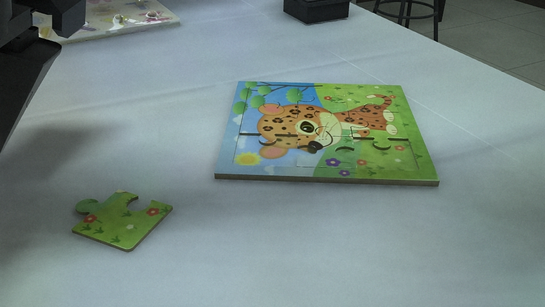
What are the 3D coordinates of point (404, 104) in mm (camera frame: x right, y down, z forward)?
(108, -40, 391)

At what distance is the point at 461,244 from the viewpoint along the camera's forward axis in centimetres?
26.2

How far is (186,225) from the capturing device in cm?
27.4

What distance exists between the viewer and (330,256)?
0.254 meters

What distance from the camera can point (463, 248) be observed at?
0.260 metres

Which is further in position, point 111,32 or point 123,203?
point 111,32

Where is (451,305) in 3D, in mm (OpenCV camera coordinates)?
(85, 72, 227)

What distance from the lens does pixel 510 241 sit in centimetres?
26.4

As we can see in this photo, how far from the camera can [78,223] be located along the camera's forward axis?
27.5 centimetres

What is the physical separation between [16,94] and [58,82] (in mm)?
170

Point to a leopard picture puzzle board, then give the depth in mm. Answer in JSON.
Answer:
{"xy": [379, 168], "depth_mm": 318}

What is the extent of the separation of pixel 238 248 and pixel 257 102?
0.537ft

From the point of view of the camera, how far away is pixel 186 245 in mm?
260

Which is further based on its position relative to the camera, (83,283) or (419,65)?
(419,65)

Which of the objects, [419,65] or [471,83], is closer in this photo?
[471,83]

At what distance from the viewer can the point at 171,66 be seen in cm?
46.8

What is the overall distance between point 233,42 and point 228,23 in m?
0.068

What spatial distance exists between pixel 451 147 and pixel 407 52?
19.0cm
